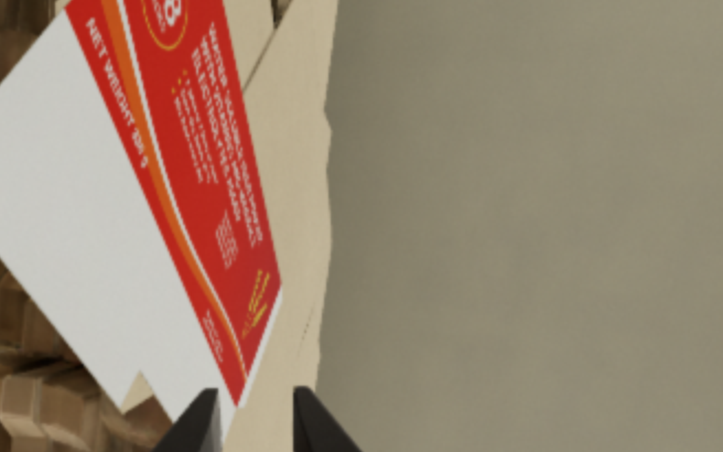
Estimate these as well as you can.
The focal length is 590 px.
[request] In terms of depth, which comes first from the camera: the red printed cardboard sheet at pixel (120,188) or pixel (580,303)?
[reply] the red printed cardboard sheet at pixel (120,188)
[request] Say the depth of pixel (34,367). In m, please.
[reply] 0.347 metres
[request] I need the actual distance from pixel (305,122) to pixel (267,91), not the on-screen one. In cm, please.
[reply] 7.9 centimetres
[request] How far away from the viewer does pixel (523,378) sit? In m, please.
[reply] 1.382 metres
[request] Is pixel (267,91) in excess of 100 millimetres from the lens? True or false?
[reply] true
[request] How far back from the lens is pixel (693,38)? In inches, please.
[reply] 54.2 inches
